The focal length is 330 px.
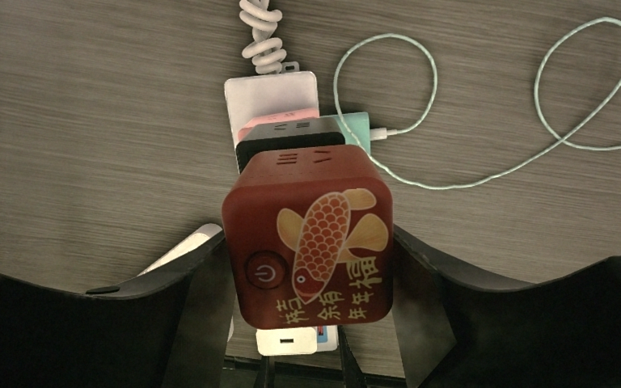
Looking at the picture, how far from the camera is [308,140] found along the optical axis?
0.177 m

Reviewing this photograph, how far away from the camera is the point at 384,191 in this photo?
106 millimetres

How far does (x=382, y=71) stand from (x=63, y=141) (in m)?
0.313

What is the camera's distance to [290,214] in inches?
4.20

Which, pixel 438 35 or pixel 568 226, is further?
pixel 568 226

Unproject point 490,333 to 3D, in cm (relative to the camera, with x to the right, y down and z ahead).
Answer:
(3.3, 2.6, 6.2)

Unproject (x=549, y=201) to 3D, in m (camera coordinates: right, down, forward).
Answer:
(0.249, 0.008, 0.350)

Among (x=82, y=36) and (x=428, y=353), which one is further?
(x=82, y=36)

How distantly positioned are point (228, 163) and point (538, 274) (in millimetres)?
366

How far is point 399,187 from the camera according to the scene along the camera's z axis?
34.4 cm

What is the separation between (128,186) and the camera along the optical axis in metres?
0.343

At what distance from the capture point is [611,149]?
33.0 cm

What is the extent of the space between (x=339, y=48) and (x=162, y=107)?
0.567 ft

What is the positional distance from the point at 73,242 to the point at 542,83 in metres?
0.500

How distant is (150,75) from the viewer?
0.306 meters

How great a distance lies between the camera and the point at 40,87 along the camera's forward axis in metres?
0.309

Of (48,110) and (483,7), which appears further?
(48,110)
